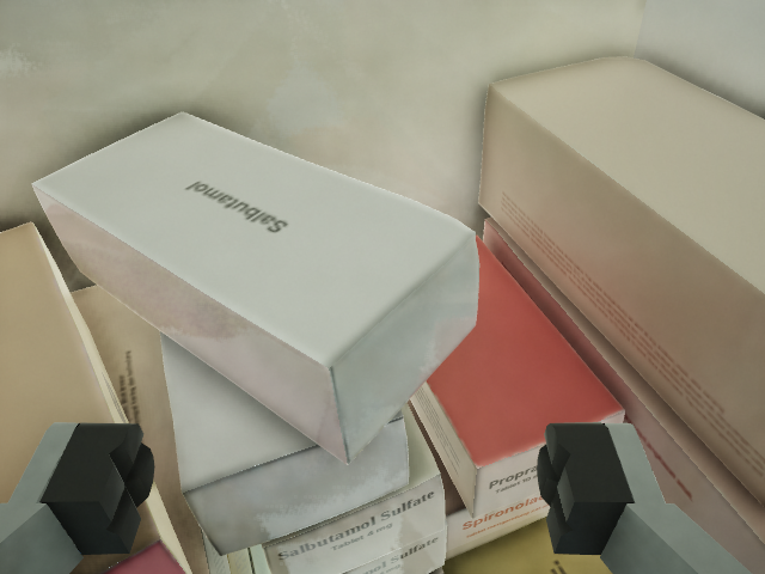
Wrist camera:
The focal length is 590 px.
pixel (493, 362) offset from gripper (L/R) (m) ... 0.05 right
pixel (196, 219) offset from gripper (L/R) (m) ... 0.04 left
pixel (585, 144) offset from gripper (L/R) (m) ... 0.08 right
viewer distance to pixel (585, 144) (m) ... 0.20
